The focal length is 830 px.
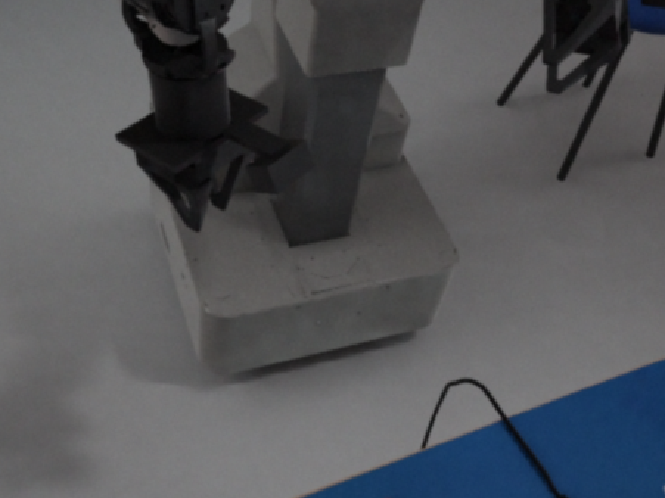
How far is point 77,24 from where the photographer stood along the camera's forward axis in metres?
2.256

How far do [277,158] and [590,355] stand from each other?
1.358 meters

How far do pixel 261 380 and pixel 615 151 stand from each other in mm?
1196

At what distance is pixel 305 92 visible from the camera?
4.198 feet

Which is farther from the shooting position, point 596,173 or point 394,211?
point 596,173

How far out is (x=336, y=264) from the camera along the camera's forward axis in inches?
59.66

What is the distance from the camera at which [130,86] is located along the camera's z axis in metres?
2.127

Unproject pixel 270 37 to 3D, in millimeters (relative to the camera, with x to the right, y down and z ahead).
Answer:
(-108, -370, 1454)

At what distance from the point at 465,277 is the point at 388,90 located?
18.58 inches

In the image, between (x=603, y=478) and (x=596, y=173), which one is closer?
(x=603, y=478)

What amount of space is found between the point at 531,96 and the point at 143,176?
43.33 inches

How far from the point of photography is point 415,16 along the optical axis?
118.2 cm

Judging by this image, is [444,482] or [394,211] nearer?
[444,482]

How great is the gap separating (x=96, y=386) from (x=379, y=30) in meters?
0.865

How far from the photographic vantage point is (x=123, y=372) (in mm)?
1605

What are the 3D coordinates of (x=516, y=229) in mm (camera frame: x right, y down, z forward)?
(442, -48, 1991)

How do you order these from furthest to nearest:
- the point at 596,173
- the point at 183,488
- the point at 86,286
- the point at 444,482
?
the point at 596,173 > the point at 86,286 > the point at 183,488 > the point at 444,482

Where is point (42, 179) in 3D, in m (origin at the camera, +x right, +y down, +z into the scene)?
(-0.657, -0.158, 1.888)

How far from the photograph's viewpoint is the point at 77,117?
2.030 metres

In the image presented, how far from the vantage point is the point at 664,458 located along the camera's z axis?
792 mm

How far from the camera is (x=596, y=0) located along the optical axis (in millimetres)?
748

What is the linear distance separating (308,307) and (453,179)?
29.34 inches

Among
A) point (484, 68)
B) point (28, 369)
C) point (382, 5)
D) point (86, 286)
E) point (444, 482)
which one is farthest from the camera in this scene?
point (484, 68)
